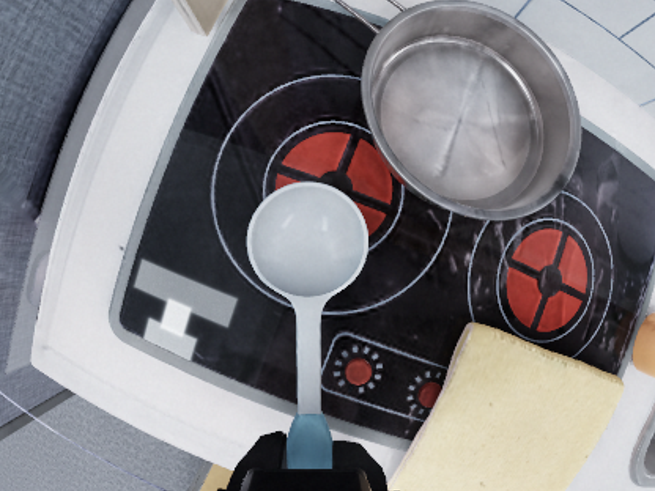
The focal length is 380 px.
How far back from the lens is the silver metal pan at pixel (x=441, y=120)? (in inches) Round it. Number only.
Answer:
6
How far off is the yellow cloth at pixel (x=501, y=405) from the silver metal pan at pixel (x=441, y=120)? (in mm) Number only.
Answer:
134
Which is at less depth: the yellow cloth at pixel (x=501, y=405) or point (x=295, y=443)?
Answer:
point (x=295, y=443)
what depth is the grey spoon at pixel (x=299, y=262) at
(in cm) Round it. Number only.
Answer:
14
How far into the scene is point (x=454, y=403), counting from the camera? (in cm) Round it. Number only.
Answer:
15
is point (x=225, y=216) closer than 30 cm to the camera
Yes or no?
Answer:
Yes.
